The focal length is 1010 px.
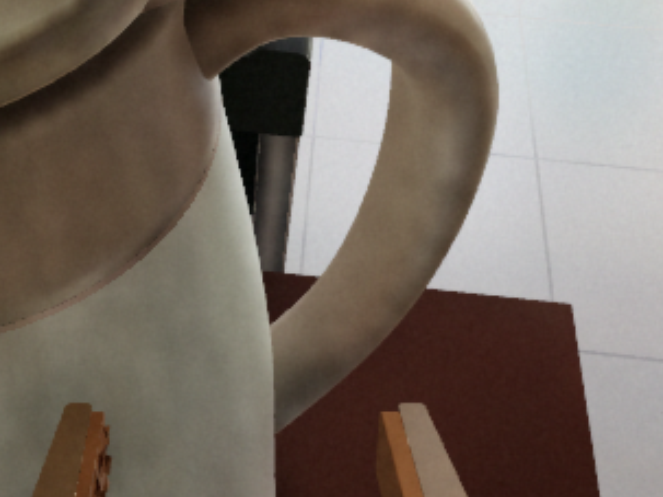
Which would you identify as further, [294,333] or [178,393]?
[294,333]

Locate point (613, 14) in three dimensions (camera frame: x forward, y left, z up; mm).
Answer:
(1590, -431, 362)

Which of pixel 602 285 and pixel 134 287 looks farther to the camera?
pixel 602 285

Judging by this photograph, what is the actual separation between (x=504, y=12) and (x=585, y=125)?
0.25m

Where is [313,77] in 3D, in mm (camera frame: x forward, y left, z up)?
(1437, 25, 245)

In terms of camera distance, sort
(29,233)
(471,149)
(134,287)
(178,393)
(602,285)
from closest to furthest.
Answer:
(29,233), (134,287), (178,393), (471,149), (602,285)

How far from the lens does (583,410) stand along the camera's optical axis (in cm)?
38.1

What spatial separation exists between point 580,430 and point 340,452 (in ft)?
0.28

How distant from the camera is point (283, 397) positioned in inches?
11.81

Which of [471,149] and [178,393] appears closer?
[178,393]

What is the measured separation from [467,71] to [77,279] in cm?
9.0

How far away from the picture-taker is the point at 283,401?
30.0 cm

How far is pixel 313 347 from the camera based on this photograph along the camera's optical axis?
0.29 metres

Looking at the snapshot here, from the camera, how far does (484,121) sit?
22.0 cm

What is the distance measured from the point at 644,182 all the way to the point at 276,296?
3.521ft

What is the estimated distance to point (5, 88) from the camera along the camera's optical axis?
136mm

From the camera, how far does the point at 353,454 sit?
36.0 centimetres

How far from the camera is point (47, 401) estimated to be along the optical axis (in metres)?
0.18

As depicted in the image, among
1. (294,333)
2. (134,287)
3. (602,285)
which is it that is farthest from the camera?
(602,285)

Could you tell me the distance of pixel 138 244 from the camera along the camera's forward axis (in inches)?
6.83

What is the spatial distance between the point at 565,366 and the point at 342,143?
0.99 metres

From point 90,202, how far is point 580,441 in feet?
0.85

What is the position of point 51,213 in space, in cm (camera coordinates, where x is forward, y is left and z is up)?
(15.6, 4.4, 0.5)
